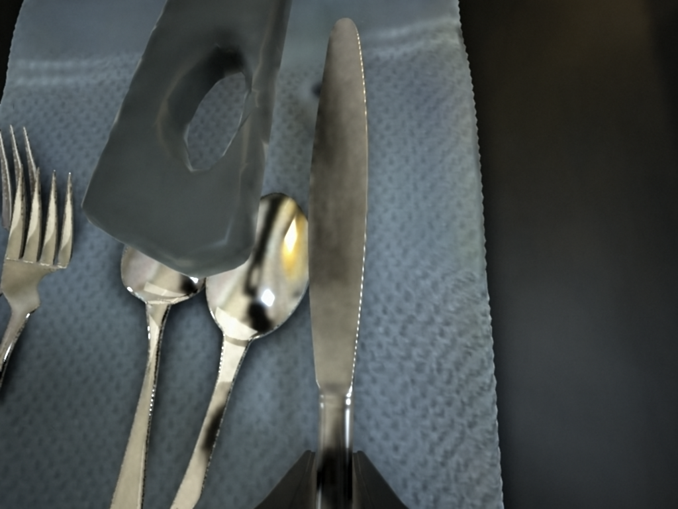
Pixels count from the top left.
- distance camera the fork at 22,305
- 16.6 cm
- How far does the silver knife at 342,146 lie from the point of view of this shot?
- 12.9 cm
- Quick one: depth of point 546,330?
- 16.6 cm
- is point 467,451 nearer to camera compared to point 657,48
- yes
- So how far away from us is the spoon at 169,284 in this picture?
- 15.4 cm
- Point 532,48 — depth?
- 20.0 cm
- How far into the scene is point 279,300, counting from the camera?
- 15.2 cm
